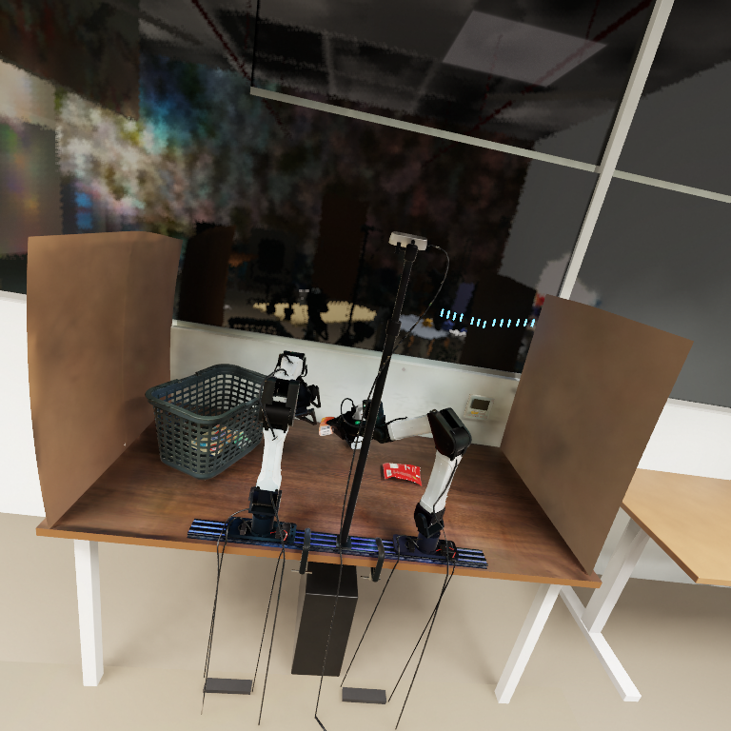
The estimated distance from the red candy bag at 404,472 to point 474,108 is 4.8 ft.
Looking through the camera, the red candy bag at 404,472 is about 5.3 ft away.
The straight-line distance between the grey plastic basket at 197,469 and point 280,452 is 1.4 ft.
The grey plastic basket at 197,469 and point 46,429 differ in depth, and the closer of them is point 46,429.
